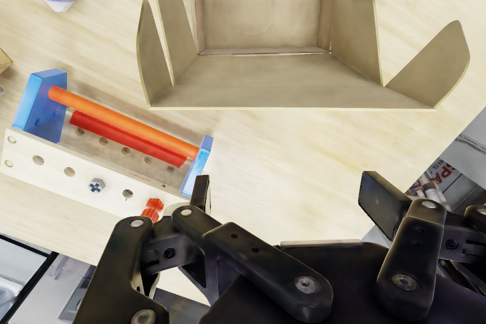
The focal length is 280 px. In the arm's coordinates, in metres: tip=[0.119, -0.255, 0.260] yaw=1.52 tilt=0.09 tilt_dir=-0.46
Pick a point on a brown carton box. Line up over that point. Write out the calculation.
Brown carton box: pixel (424, 84)
Where the gripper would land: (255, 84)
Offset right in the image ≈ 0.098 m
Offset up in the image ≈ 0.047 m
Image right, in the arm's axes = (cos(yaw), sin(yaw)) = (cos(1.52), sin(1.52)) = (0.051, 0.999)
Image up, in the arm's axes = (-sin(yaw), cos(yaw)) = (-0.999, 0.051)
Move = offset right × image right + offset up × image up = 0.098 × (0.051, 0.999) + 0.047 × (-0.999, 0.051) = (-0.042, 0.100) m
Goal = tip + move = (0.119, -0.255) + (-0.042, 0.100) = (0.077, -0.155) m
Distance to move = √((-0.042)² + 0.100²) = 0.108 m
Lined up already (within 0.02 m)? 0.108 ≥ 0.02, so no
